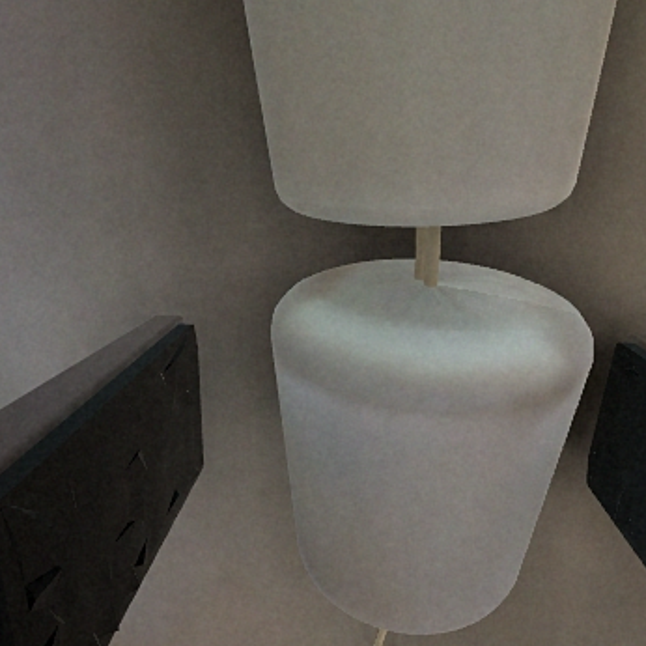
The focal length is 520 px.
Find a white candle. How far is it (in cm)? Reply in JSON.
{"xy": [398, 544], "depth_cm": 5.7}
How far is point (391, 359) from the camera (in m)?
0.048
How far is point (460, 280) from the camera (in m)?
0.064
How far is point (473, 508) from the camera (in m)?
0.054
